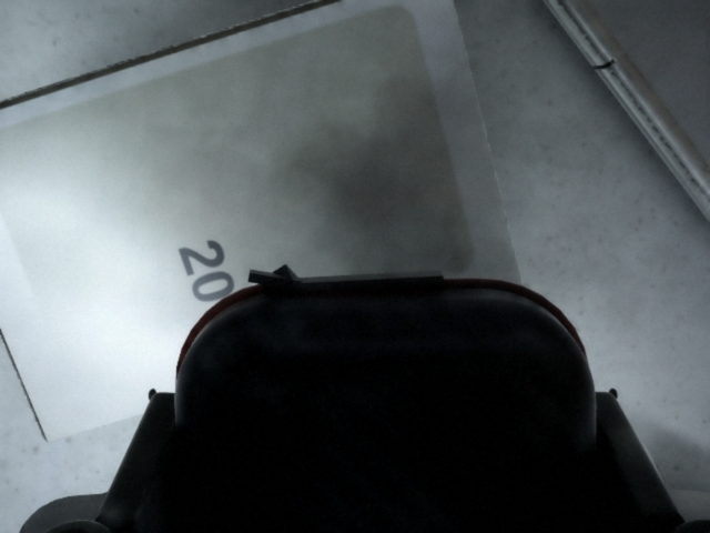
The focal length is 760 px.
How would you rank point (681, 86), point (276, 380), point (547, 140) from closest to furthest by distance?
point (276, 380) → point (681, 86) → point (547, 140)

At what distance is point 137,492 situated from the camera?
0.12 meters

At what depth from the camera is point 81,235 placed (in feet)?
0.61

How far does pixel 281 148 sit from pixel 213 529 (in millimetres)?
91

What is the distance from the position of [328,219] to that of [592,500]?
9.1 cm

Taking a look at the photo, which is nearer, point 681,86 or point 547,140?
point 681,86

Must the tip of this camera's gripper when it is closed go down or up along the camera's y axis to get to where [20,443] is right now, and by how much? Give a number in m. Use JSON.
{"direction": "down", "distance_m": 0.038}

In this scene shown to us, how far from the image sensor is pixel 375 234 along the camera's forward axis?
188 millimetres

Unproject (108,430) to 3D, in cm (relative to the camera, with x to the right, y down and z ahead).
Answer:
(-9.6, 6.3, 29.6)

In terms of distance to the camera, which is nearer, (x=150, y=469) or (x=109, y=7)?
(x=150, y=469)

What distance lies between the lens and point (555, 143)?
0.27 metres

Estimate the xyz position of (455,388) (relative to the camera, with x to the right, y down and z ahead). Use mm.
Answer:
(16, 19, 119)

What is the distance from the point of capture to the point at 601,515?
12.9 cm

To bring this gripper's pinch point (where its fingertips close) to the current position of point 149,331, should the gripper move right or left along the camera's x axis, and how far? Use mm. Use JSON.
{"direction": "left", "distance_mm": 57}

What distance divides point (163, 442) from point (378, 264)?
0.08 m

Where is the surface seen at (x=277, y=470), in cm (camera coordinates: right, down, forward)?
(-1.2, 3.3, 12.2)

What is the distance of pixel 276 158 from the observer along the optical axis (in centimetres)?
18.3

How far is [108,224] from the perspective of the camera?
7.33 inches

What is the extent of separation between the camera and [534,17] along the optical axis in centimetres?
26.4

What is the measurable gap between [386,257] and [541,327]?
7.1cm

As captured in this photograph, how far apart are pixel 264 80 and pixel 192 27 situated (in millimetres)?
98

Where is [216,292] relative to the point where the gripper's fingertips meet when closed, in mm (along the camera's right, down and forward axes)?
(-40, -24, 29)

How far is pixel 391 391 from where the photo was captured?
0.389 feet

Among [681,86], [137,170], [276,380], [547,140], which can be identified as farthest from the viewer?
[547,140]

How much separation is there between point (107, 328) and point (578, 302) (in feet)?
0.58

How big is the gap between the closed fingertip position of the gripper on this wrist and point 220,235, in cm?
6.0

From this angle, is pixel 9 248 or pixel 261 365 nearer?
pixel 261 365
